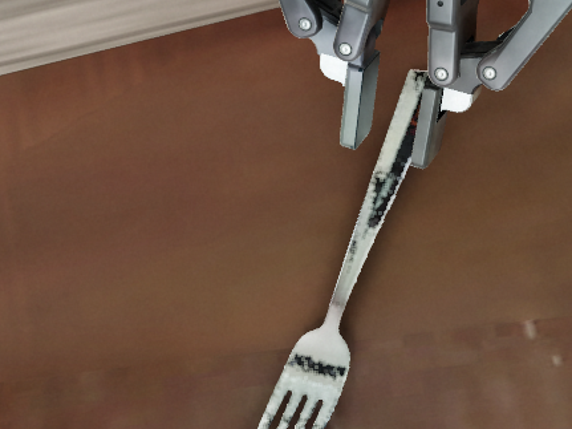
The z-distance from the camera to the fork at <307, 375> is 0.596 m.
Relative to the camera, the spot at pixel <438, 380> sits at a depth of 0.591 m.
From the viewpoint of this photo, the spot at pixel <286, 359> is 0.603 m away.
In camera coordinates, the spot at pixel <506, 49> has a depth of 0.551 m.
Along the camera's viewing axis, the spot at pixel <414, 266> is 0.615 m out.
